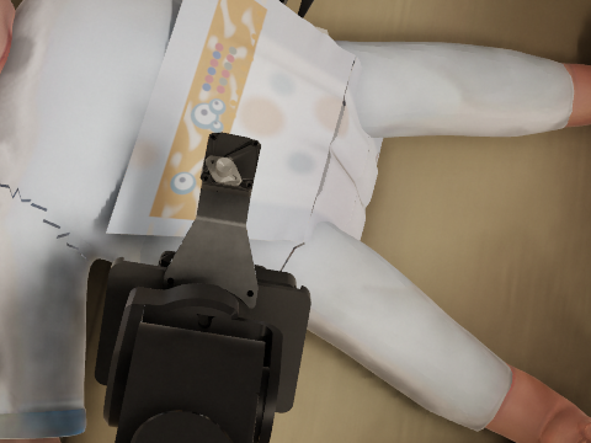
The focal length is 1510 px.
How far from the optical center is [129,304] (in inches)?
27.63

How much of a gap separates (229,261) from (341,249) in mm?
130

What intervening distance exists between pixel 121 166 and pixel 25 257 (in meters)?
0.073

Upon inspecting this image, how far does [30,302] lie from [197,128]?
0.441 feet

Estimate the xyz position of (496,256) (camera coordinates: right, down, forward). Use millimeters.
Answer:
(126, 22, 946)

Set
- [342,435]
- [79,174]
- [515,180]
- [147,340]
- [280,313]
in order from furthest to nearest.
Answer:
[515,180] > [342,435] > [79,174] > [280,313] > [147,340]

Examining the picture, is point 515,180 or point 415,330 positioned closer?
point 415,330

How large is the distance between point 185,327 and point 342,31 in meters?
0.344

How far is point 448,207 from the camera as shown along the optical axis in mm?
954

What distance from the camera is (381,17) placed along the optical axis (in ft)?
3.267

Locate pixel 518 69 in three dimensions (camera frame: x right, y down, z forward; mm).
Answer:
(137, -94, 930)

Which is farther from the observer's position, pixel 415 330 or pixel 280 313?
pixel 415 330

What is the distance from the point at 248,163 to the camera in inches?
28.59

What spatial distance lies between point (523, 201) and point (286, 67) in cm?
18.8

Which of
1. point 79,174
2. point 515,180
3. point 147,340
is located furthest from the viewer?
point 515,180

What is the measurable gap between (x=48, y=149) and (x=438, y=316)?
241 millimetres

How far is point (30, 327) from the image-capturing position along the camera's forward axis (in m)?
0.831

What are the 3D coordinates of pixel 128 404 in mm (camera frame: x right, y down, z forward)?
(-71, 77, 637)

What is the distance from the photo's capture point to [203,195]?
742mm

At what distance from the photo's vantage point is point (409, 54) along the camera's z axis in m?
0.912

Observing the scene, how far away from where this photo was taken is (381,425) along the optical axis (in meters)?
0.901

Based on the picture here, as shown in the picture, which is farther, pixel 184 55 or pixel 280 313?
pixel 184 55

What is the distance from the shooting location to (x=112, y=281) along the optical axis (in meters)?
0.750
